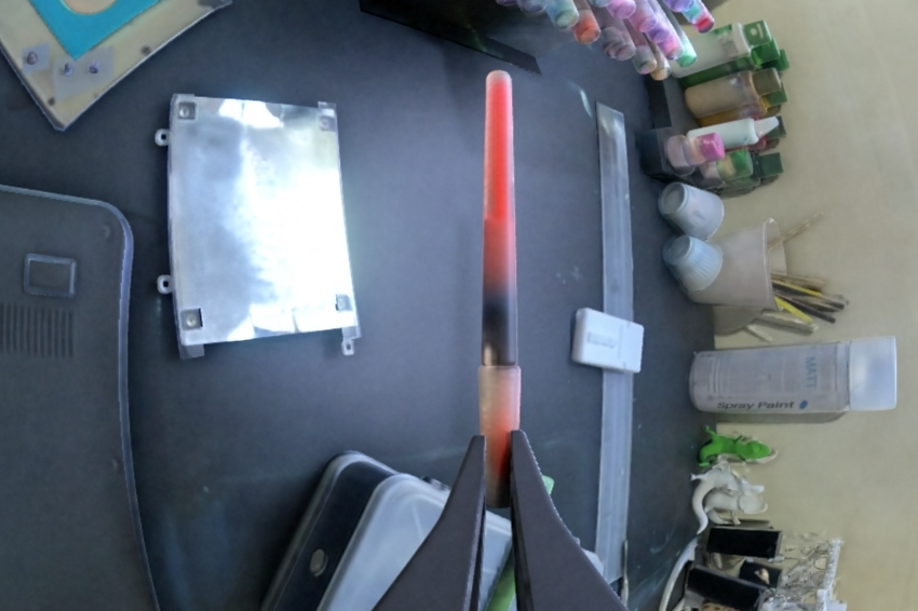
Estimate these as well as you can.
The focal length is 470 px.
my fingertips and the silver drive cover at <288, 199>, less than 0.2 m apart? Yes
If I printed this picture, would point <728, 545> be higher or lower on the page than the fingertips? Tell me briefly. In the picture, point <728, 545> appears lower than the fingertips.
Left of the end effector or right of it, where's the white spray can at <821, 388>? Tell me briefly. That's right.
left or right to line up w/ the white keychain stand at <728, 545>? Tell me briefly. Right, that's it.
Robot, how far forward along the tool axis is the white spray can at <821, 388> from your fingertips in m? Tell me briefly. Close to 0.140 m.
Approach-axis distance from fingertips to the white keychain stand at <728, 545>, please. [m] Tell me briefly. Estimated 0.078 m.
